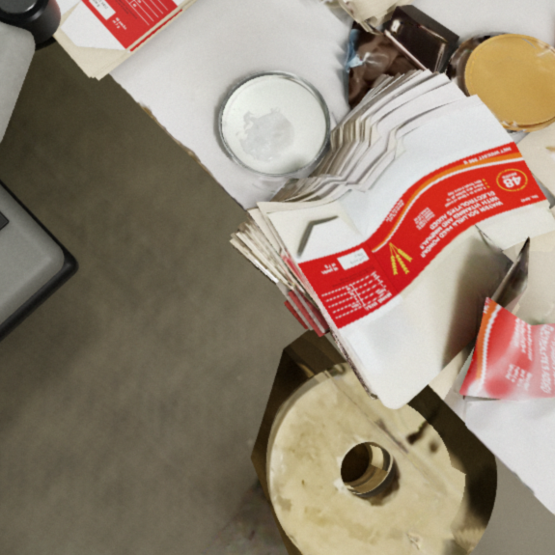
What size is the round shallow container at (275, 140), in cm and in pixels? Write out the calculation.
Physical span ≈ 14.7 cm
Edge pixels: (235, 84), (313, 161)
Span in the image = √((313 − 235)² + (161 − 84)²) = 110 px
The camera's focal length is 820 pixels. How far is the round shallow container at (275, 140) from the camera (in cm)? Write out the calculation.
Depth = focal length × physical span / span in the image = 820 × 14.7 / 110 = 109.6 cm
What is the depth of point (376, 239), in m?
1.015
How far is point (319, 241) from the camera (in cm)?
99.6
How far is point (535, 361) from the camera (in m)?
1.000
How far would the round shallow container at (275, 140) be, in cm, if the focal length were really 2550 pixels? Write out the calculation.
Depth = focal length × physical span / span in the image = 2550 × 14.7 / 110 = 340.8 cm
